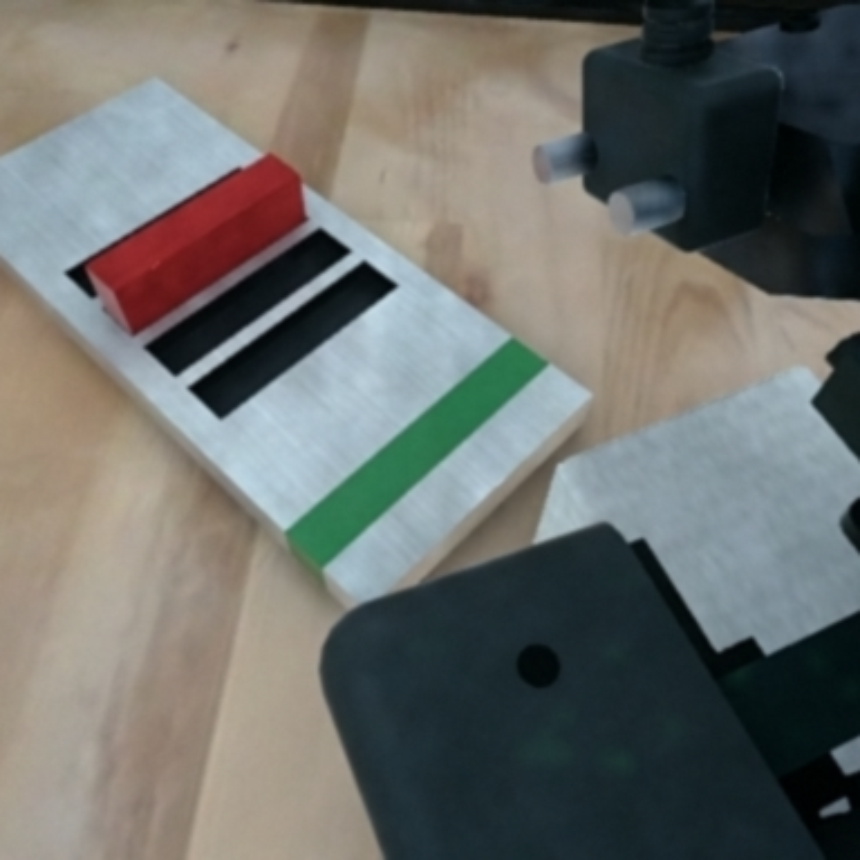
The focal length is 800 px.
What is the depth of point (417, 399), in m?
0.218
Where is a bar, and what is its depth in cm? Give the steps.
Position in the image: (211, 227)
Opposite edges: (103, 303), (302, 182)
Size in pixels = sqrt((302 - 103)^2 + (303 - 182)^2) = 233 px
Real size: about 6.8 cm
Depth = focal length * real size / size in pixels = 800 * 6.8 / 233 = 23.3 cm
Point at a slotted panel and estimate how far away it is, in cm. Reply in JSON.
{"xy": [350, 402], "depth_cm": 21.8}
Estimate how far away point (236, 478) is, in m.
0.205
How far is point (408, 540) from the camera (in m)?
0.196
